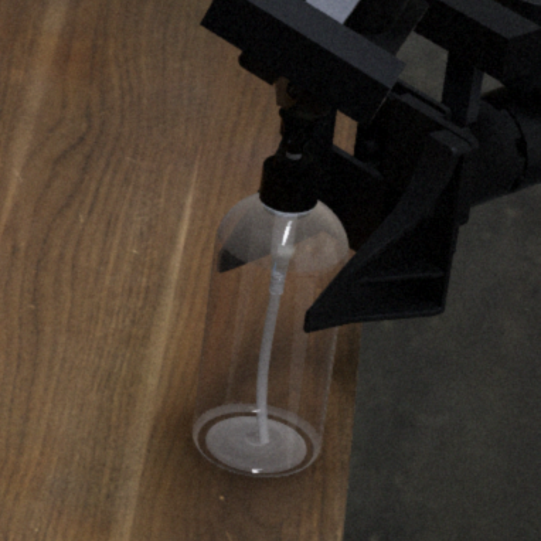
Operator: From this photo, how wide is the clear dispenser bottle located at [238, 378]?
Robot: The width of the clear dispenser bottle located at [238, 378] is 0.2 feet.
